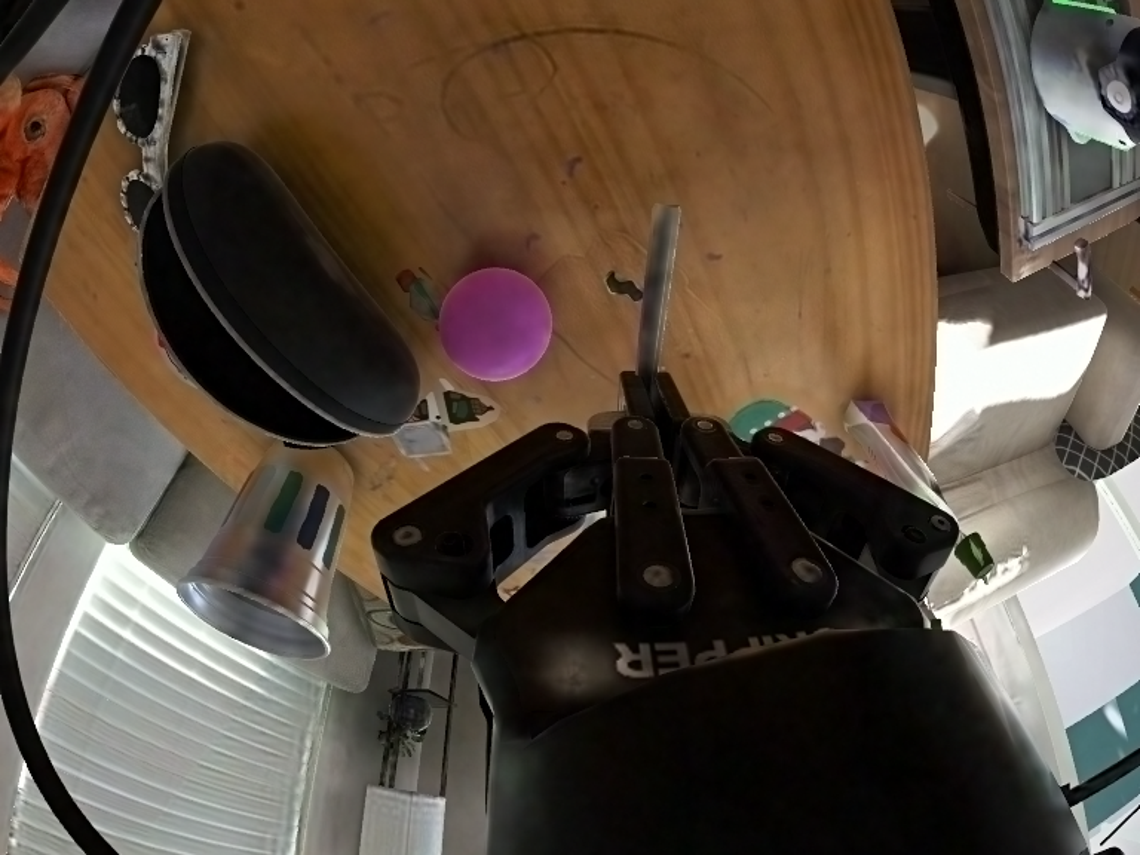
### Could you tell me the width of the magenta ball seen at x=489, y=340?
4.7 cm

